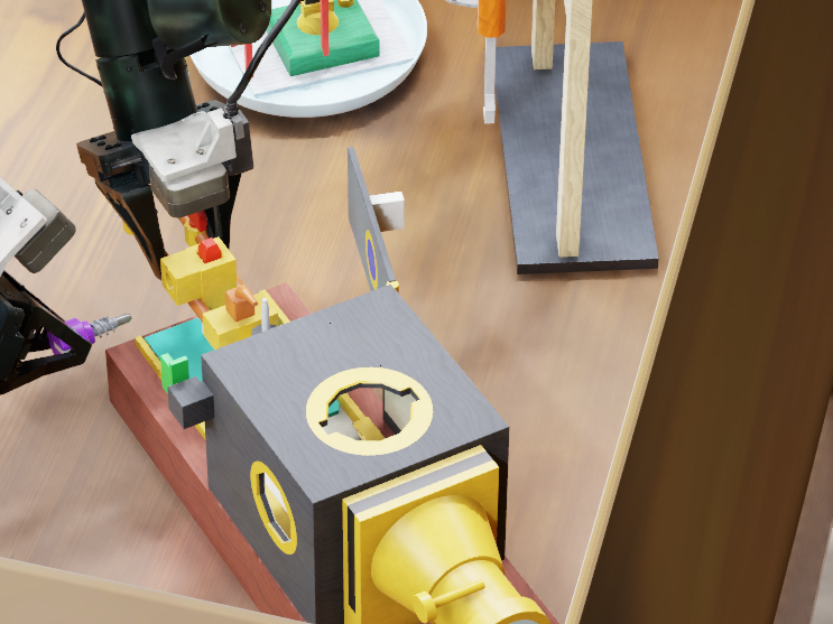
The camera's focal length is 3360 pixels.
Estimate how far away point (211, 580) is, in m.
2.207
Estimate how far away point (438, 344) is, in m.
2.106
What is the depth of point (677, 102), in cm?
252.0
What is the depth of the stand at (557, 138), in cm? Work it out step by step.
True size ≈ 10.2 cm
Edge pixels: (501, 145), (637, 129)
Apparent size = sqrt((637 - 501)^2 + (145 - 129)^2) = 137 px
Distance = focal length * true size / apparent size = 3360 * 10.2 / 137 = 250.2 cm
